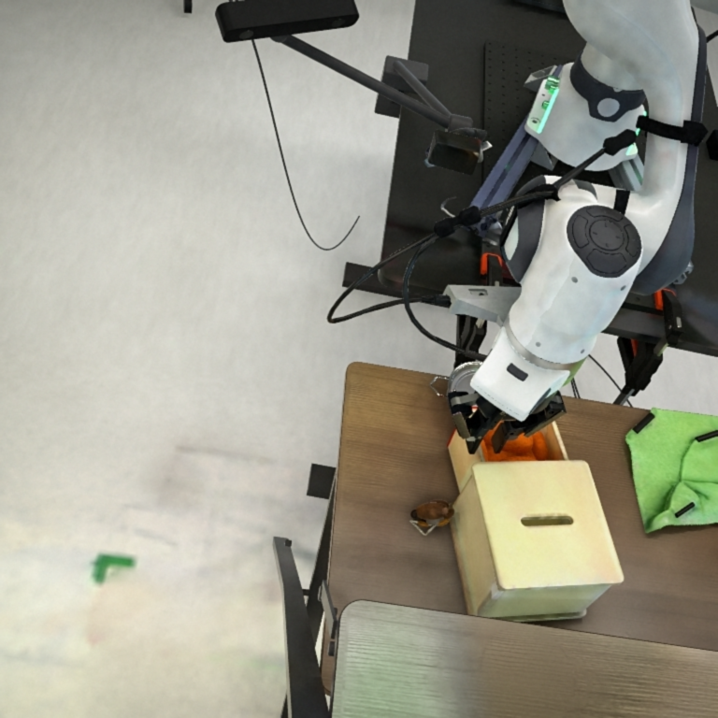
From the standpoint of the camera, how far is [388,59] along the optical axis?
4.829 feet

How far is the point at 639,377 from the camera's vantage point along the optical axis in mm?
1276

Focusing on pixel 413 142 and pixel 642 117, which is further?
pixel 413 142

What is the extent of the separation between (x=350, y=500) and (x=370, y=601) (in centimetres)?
21.9

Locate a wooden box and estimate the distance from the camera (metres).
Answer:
[528, 541], 0.945 metres

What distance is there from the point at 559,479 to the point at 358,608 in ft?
0.993

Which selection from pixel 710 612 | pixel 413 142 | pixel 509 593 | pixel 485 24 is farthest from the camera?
pixel 485 24

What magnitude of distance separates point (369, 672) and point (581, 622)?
333 mm

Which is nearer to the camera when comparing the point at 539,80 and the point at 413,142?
the point at 413,142

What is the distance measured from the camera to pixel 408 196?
131.9 cm

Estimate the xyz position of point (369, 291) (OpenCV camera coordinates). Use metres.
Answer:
(0.028, -0.177, 2.233)

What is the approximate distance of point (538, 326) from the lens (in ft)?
2.605

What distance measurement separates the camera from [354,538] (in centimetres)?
102.9

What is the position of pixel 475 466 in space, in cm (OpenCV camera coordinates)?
(13.5, 12.4, 99.1)

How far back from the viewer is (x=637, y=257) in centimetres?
73.8

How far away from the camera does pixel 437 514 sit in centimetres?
102.9

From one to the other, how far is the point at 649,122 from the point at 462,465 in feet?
1.520

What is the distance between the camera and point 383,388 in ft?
3.841
